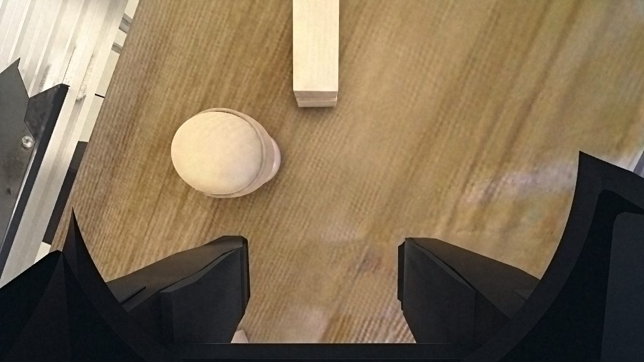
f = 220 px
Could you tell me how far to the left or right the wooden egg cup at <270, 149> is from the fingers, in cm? 3.0 cm left, roughly.
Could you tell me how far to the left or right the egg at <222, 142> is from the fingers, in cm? 4.4 cm left, roughly.
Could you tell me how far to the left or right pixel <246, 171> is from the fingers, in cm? 3.7 cm left, roughly.
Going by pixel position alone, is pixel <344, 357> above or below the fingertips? Pixel <344, 357> appears below the fingertips in the 2D image.
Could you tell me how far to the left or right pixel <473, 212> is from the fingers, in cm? 12.1 cm right, roughly.
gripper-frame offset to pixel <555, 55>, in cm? The gripper should go 18.0 cm right, 12.0 cm up and 10.4 cm forward.
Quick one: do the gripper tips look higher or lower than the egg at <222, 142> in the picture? The gripper tips are lower in the picture.
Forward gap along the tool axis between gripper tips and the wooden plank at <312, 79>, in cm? That'd be 7.2 cm.
